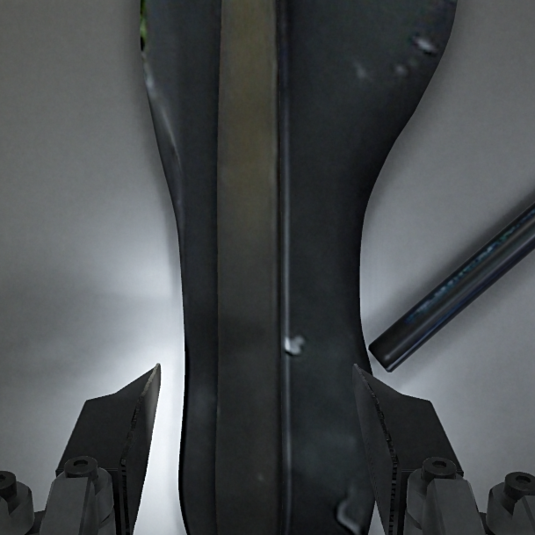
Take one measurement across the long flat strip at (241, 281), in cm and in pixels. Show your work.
True span: about 1.8 cm
Endpoints: (218, 281), (281, 281)
Apparent span = 281 - 218 = 63 px
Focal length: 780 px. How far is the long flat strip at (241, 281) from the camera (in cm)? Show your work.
Depth = focal length * true span / apparent span = 780 * 1.8 / 63 = 22.3 cm
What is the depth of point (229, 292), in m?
0.224
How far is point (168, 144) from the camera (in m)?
0.221
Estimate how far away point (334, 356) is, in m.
0.229
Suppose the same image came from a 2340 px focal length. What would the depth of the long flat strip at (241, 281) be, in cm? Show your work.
Depth = focal length * true span / apparent span = 2340 * 1.8 / 63 = 66.9 cm
